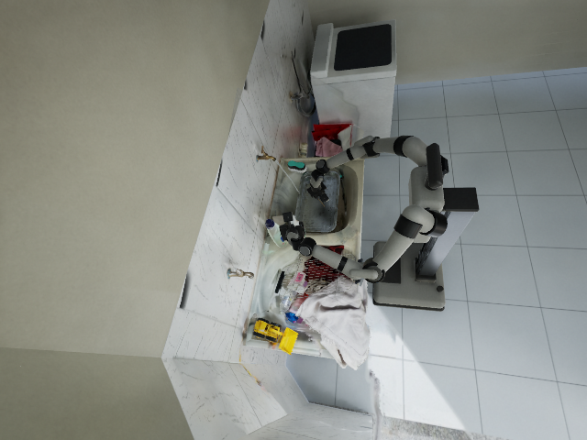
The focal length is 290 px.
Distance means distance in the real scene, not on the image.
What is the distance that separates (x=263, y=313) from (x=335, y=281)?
0.410 metres

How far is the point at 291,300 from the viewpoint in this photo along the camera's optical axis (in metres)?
1.652

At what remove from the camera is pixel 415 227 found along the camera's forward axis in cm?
103.5

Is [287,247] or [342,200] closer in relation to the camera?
[287,247]

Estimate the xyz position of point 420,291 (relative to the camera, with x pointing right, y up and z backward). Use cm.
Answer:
(88.7, -50.3, -203.2)

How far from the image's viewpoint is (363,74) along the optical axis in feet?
6.945

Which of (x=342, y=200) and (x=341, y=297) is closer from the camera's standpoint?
(x=341, y=297)

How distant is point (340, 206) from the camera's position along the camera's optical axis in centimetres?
193.3

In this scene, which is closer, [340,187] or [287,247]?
[287,247]

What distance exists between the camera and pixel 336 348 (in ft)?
4.318

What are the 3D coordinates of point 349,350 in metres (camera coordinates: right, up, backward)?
(0.255, -0.590, -1.314)

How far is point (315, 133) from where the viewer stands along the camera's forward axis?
256.4 centimetres

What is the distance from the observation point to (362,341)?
1351mm

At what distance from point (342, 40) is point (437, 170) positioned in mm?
1840

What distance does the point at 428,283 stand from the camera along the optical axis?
6.707ft

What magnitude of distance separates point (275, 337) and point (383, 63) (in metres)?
1.981

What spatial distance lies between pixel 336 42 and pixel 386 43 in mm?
402
